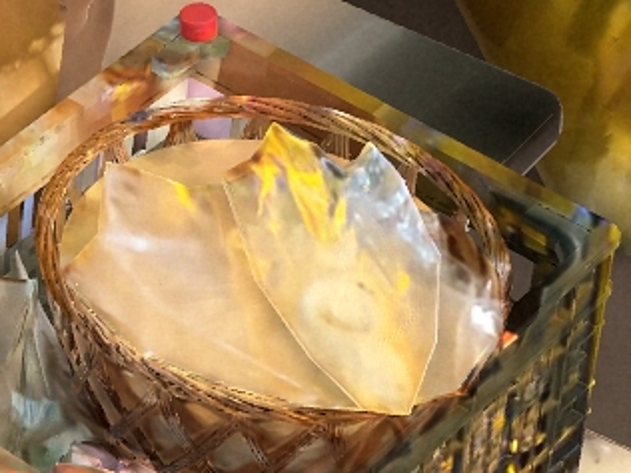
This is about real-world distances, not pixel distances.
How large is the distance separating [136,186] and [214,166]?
0.291ft

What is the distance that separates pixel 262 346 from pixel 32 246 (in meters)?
0.284

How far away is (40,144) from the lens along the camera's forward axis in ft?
7.812

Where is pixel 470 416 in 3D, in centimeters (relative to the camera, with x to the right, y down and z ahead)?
(8.9, 10.3, 221.9)

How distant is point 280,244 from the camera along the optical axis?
2.181m

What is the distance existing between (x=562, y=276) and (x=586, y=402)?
0.328 ft

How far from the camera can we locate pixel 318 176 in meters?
2.213

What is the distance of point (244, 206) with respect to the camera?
2.211 meters

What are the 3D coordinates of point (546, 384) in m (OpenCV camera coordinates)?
(0.137, 0.088, 2.297)

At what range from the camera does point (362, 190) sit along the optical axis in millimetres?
2203

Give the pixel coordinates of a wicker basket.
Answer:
(422, 162)

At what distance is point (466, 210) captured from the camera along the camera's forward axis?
7.535 ft

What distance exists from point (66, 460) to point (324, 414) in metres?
0.171

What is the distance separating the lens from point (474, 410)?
222.2cm

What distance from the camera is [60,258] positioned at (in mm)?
2224
